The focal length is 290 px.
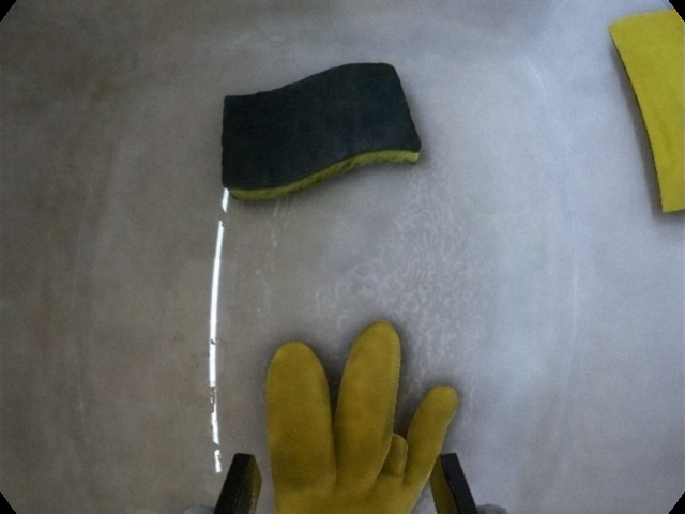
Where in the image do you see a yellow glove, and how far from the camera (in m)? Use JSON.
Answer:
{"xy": [341, 463], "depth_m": 0.120}

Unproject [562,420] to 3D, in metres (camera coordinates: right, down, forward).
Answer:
(0.156, 0.116, 0.137)

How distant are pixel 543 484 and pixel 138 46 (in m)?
0.493

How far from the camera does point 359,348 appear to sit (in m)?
0.145

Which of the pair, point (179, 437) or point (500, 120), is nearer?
point (179, 437)

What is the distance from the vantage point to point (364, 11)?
160mm

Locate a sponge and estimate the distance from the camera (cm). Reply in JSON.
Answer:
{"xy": [336, 115], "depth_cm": 15.1}

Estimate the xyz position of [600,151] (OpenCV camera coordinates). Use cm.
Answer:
(17.7, -7.2, 12.9)

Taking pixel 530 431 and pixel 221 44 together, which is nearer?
pixel 530 431

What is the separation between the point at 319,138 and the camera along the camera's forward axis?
0.489 ft

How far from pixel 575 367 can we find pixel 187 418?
263 millimetres

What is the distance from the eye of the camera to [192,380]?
152mm

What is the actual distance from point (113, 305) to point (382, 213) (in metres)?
0.196

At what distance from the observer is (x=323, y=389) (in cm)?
13.3

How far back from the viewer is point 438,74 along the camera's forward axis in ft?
0.589

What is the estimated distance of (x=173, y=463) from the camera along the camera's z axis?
5.64 inches

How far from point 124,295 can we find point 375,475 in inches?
7.70

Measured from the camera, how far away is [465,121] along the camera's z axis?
0.174 metres
